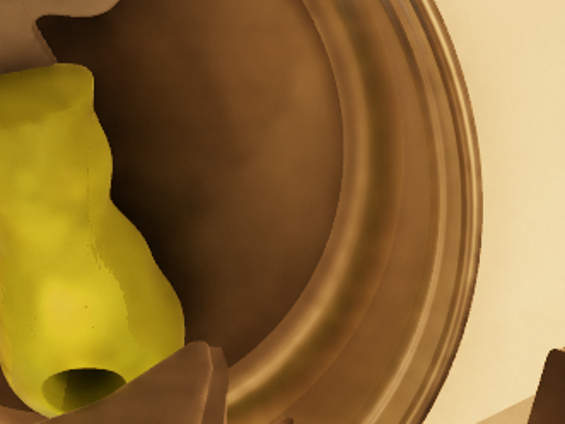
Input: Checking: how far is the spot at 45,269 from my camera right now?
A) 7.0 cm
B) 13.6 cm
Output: B
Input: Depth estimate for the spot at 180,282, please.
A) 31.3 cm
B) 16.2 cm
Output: B
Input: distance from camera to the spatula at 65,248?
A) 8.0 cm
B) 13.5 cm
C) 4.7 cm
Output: B
